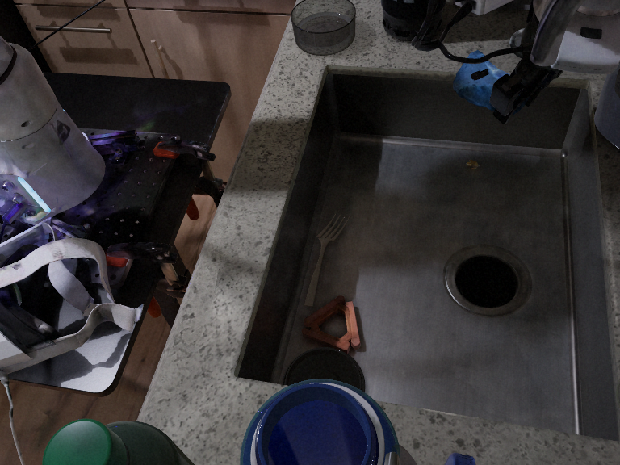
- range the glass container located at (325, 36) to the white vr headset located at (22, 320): 23.2 in
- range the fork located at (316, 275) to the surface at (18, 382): 17.0 in
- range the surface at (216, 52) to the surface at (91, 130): 19.1 in
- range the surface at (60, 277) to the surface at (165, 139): 12.6 in
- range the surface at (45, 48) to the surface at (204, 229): 26.4 in
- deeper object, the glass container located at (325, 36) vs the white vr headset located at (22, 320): the glass container
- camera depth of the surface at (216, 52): 56.4 in
